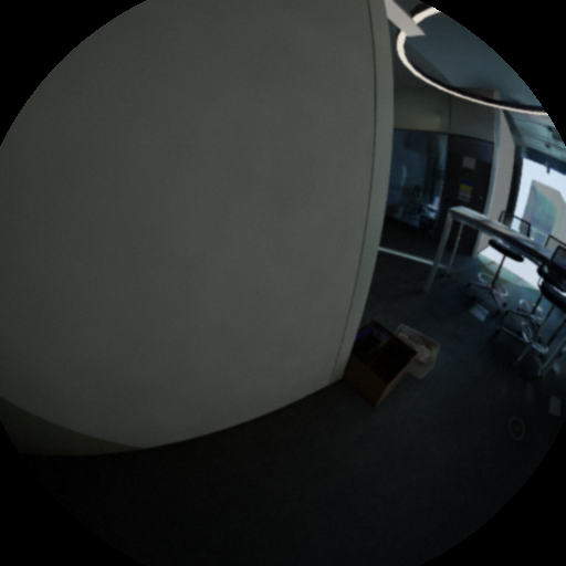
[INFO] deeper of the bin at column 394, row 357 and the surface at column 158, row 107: The bin at column 394, row 357
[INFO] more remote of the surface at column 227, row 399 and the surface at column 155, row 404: The surface at column 227, row 399
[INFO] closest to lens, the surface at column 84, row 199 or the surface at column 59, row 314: The surface at column 84, row 199
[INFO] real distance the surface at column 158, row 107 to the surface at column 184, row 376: 0.82 m
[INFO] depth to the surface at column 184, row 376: 0.69 m
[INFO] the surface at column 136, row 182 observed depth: 0.36 m
